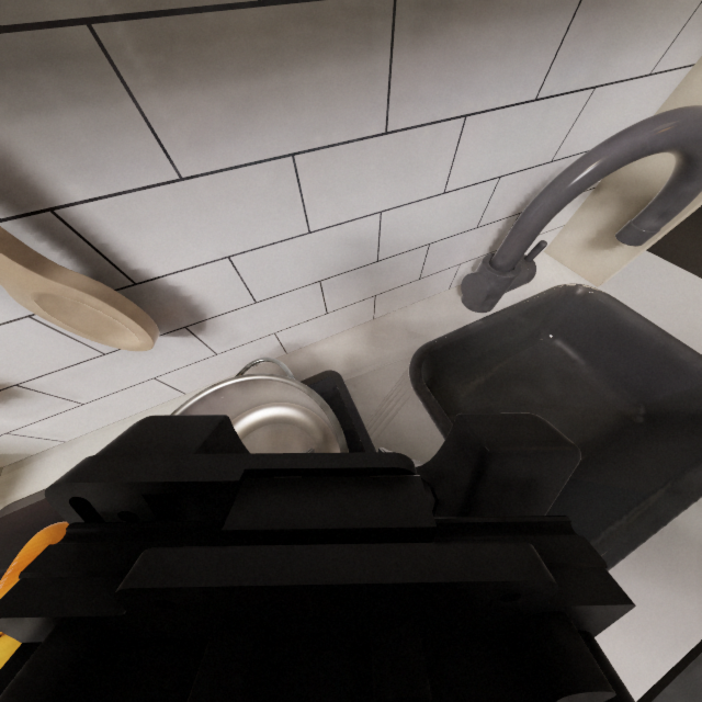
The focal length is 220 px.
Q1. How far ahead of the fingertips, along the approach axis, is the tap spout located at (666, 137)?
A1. 5.0cm.

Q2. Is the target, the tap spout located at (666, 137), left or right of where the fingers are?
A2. Right.

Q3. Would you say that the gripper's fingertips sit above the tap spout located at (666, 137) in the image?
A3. No.

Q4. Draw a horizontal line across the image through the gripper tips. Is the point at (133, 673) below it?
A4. Yes.

